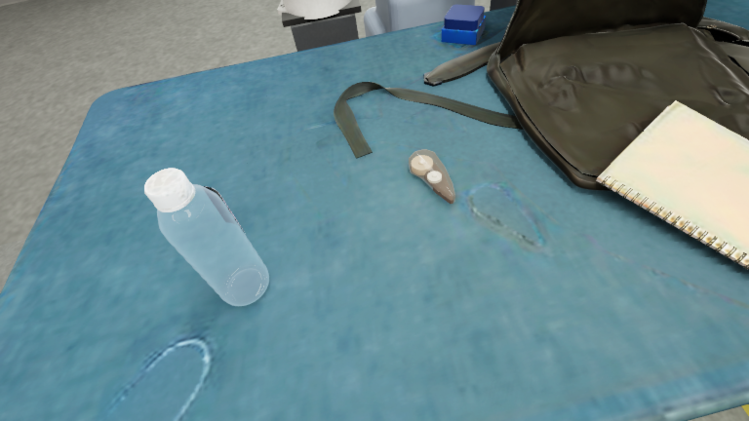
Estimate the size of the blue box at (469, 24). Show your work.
True size ≈ 7.7 cm
Opposite edges: (443, 22), (484, 26)
Apparent size = √((484 - 443)² + (26 - 22)²) = 41 px
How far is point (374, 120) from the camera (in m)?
0.576
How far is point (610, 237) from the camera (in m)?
0.402
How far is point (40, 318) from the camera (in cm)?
42.0
